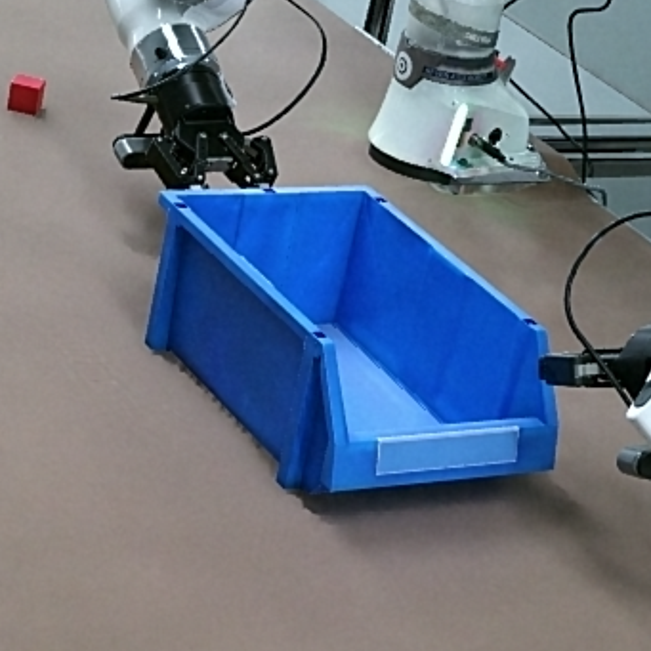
**Question:** The blue plastic bin near (323, 314) is how far from the camera?
[1] 5.1 m
[2] 2.6 m
**Answer:** [2] 2.6 m

**Question:** Depth estimate for the point at (289, 54), please.
[1] 3.4 m
[2] 1.7 m
**Answer:** [1] 3.4 m

**Question:** From the camera, how far is the point at (367, 365)?
[1] 2.5 m
[2] 4.4 m
[3] 1.4 m
**Answer:** [1] 2.5 m

**Question:** I'd like the distance from the camera to the point at (73, 420).
[1] 1.5 m
[2] 2.3 m
[3] 1.0 m
[4] 0.7 m
**Answer:** [2] 2.3 m

**Question:** Checking: how far is the point at (199, 587) from the blue plastic bin near (323, 314)?
[1] 2.3 m
[2] 0.6 m
[3] 1.1 m
[4] 4.6 m
**Answer:** [2] 0.6 m

**Question:** What's the distance from my viewpoint to the point at (399, 636)?
[1] 2.0 m
[2] 3.3 m
**Answer:** [1] 2.0 m

**Question:** What's the z-distance of the point at (16, 621) from the camera?
[1] 1.2 m
[2] 2.0 m
**Answer:** [2] 2.0 m

